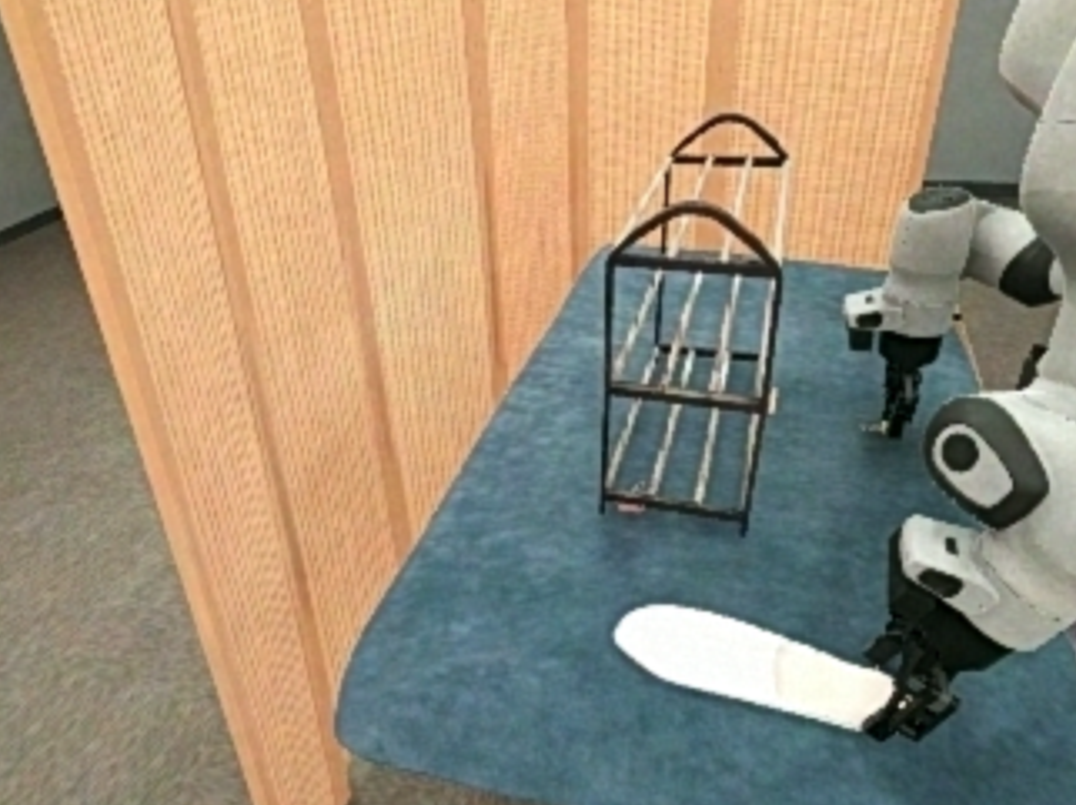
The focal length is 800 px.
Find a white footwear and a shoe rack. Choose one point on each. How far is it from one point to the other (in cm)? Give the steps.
White footwear: pixel (673, 639), depth ≈ 84.4 cm
Shoe rack: pixel (713, 399), depth ≈ 91.8 cm
Offset in the image plane ≈ 25.8 cm
Depth offset = 91.8 − 84.4 = 7.4 cm
Distance = √(offset in the image plane² + depth offset²) = √(25.8² + 7.4²) = 26.8 cm
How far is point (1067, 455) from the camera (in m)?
0.60
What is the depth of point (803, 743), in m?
0.75
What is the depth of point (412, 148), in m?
1.51
